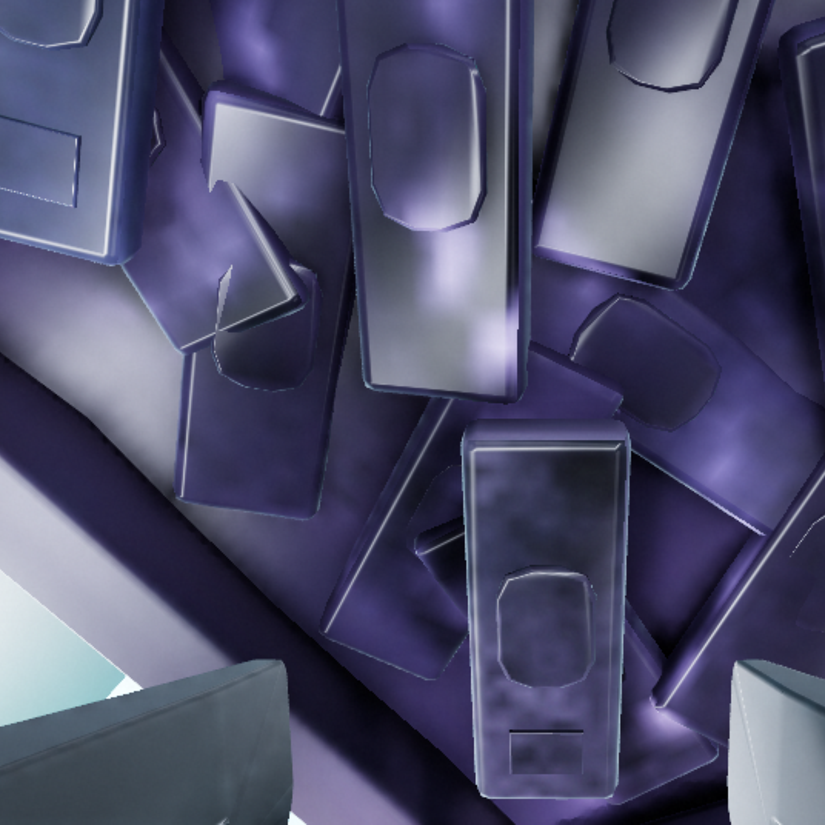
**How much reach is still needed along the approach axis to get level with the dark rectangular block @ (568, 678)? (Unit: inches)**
0.5in.

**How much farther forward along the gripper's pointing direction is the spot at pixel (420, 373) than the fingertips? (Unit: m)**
0.012m.

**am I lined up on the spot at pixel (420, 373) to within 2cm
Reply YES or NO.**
NO.

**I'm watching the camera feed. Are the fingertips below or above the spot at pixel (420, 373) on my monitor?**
Below.

